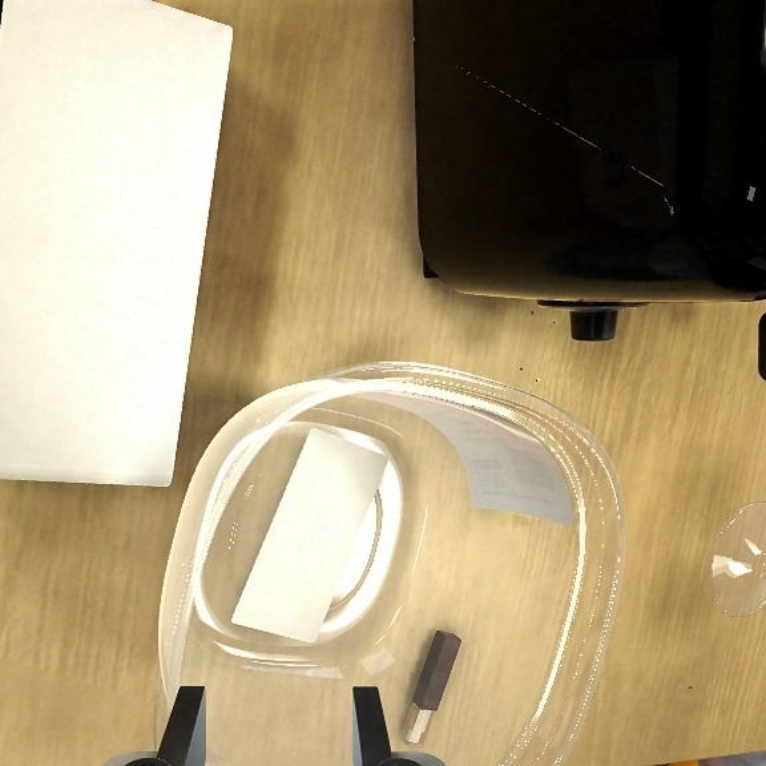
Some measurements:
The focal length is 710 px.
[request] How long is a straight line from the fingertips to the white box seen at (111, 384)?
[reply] About 124 mm.
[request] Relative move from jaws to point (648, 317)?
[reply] Right: 211 mm, up: 119 mm and forward: 231 mm.
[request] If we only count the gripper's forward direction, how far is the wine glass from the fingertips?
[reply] About 269 mm.
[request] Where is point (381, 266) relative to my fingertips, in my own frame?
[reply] Right: 46 mm, up: 141 mm and forward: 162 mm.
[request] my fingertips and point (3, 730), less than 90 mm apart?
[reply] Nope.
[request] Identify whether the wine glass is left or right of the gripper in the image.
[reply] Right.
